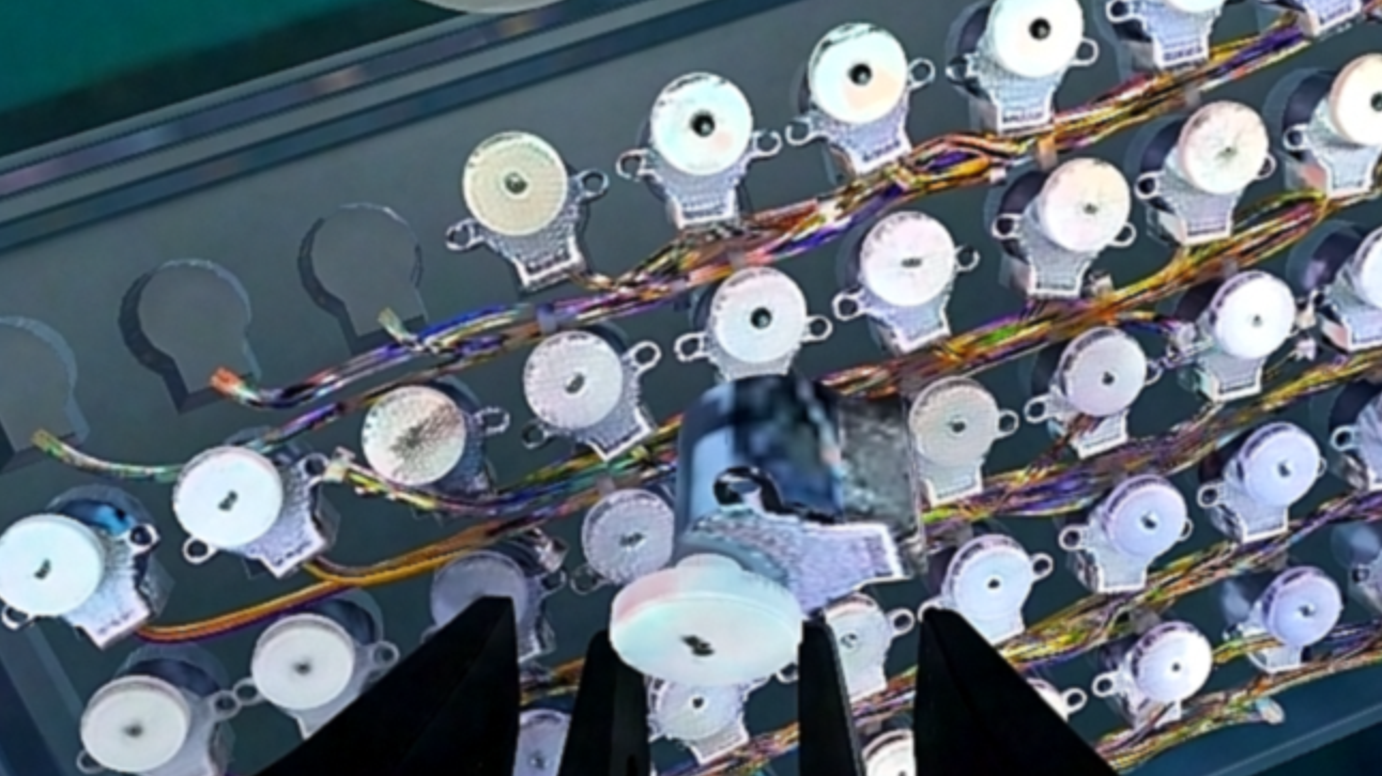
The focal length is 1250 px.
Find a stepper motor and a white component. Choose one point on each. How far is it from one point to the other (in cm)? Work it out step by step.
Stepper motor: pixel (685, 140), depth: about 27.0 cm
White component: pixel (1089, 193), depth: about 29.2 cm
Offset in the image plane: about 9.4 cm
Depth offset = 29.2 - 27.0 = 2.2 cm
Distance = sqrt(offset in the image plane^2 + depth offset^2) = sqrt(9.4^2 + 2.2^2) = 9.7 cm
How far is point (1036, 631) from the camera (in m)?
0.332
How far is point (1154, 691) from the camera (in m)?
0.329
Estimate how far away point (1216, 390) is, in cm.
32.3
